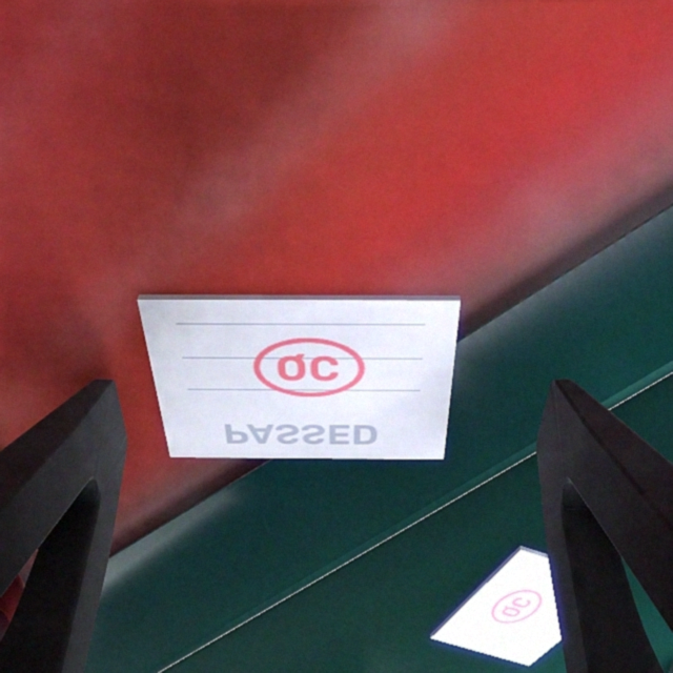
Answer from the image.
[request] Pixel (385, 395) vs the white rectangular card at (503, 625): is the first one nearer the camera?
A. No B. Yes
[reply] B.
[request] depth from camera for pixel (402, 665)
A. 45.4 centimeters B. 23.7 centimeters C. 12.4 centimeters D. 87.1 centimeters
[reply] B.
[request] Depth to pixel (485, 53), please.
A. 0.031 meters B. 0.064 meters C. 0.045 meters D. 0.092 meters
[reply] D.
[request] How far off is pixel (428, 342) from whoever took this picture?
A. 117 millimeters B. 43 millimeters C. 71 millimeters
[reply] A.
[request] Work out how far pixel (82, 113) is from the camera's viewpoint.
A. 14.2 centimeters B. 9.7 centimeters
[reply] B.
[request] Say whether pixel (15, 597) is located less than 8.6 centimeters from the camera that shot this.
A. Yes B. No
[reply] B.
